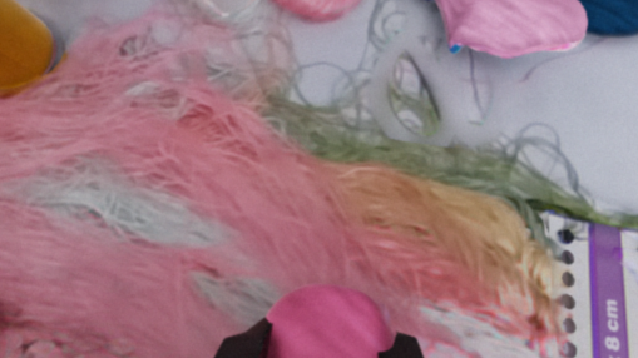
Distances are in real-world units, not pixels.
The spot at (x=460, y=23) lies at a distance from the spot at (x=494, y=283) of about 180 millimeters.
The distance between the lens and the spot at (x=528, y=86) is 279 millimeters.
Between the spot at (x=428, y=53) and the spot at (x=494, y=283), the more distant from the lens is the spot at (x=428, y=53).
The spot at (x=275, y=264) lies at roughly 230 millimeters from the camera.
Measured from the camera, the farther of the spot at (x=308, y=214) and the spot at (x=4, y=99) is the spot at (x=4, y=99).
